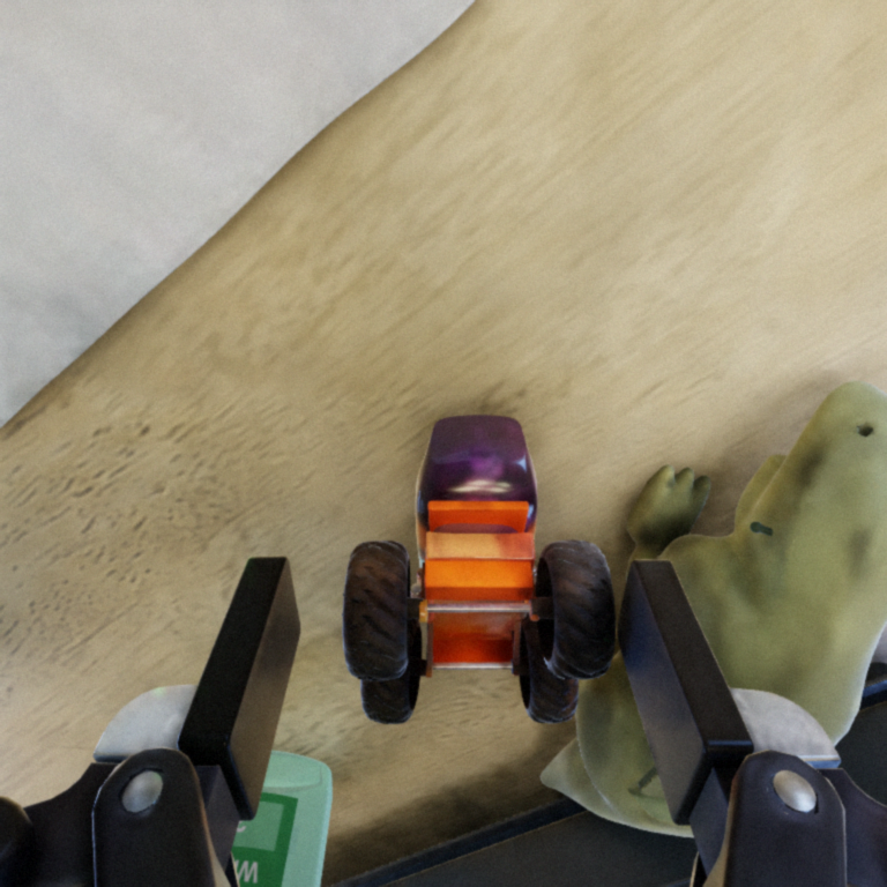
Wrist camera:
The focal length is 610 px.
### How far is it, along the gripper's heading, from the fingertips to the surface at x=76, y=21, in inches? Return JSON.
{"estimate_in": 1.4}

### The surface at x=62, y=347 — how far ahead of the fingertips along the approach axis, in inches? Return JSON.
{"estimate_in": 1.3}

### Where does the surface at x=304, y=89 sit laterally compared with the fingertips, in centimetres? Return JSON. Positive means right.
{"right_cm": -2.8}

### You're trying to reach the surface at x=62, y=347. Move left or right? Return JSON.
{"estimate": "left"}

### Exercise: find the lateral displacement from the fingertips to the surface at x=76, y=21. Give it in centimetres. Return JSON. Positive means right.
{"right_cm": -6.5}

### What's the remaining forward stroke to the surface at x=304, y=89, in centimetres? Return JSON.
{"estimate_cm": 3.6}

